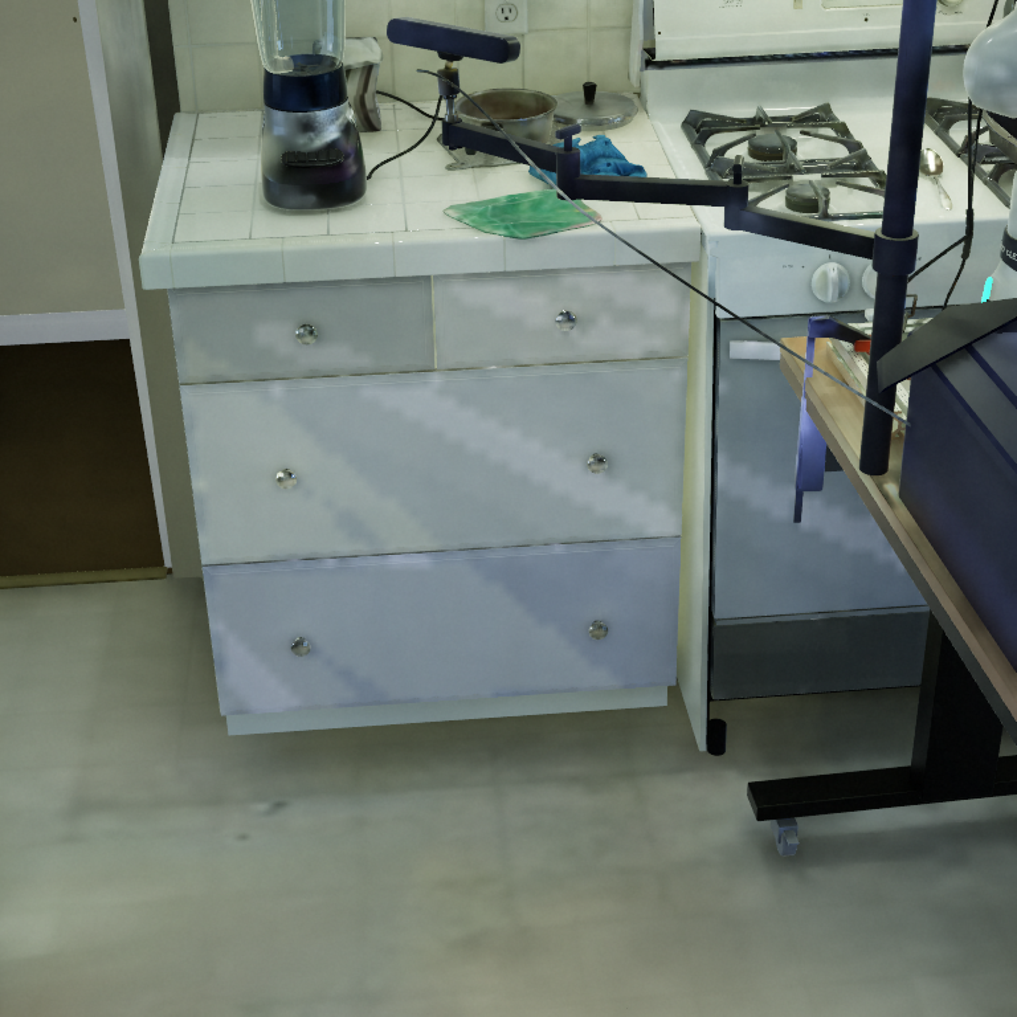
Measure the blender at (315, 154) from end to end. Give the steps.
Real span ≈ 14.8 cm
Endpoints: (261, 157), (362, 152)
Apparent span = √((362 - 261)² + (157 - 152)²) = 101 px
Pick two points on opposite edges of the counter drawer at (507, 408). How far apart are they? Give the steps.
Real span ≈ 74.2 cm
Endpoints: (185, 428), (685, 397)
Apparent span = √((685 - 185)² + (428 - 397)²) = 501 px
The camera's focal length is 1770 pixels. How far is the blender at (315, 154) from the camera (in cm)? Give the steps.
Distance from the camera = focal length × real span / apparent span = 1770 × 14.8 / 101 = 259.4 cm
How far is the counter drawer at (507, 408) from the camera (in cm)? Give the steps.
Distance from the camera = focal length × real span / apparent span = 1770 × 74.2 / 501 = 262.1 cm
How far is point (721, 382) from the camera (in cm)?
255.9
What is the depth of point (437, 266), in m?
2.486
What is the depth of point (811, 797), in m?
2.661
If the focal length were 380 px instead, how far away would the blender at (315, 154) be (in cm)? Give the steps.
Distance from the camera = focal length × real span / apparent span = 380 × 14.8 / 101 = 55.7 cm
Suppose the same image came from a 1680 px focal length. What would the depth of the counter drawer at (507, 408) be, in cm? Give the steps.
Distance from the camera = focal length × real span / apparent span = 1680 × 74.2 / 501 = 248.8 cm
